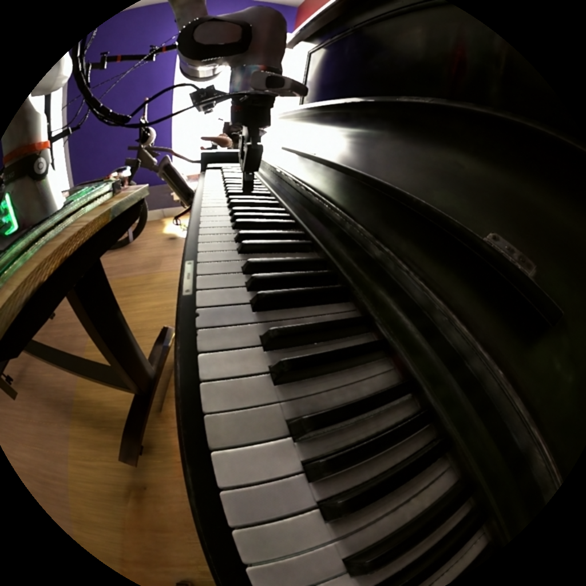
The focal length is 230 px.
How far does the point at (167, 465) lie from the point of view of this shot?
1. 107.6 cm 2. 56.7 cm 3. 29.9 cm
-> 2
How far does the white key at (279, 494) lie from the point of view of this shot?
1. 8.7 cm 2. 14.7 cm
-> 1
How far does the point at (50, 302) lie from the point of view of this shot?
1. 24.4 cm 2. 146.9 cm 3. 80.7 cm 4. 44.4 cm
-> 1
How far does the point at (358, 50) lie from the point of view of this shot?
1. 48.3 cm 2. 16.0 cm 3. 27.8 cm 4. 9.2 cm
-> 3
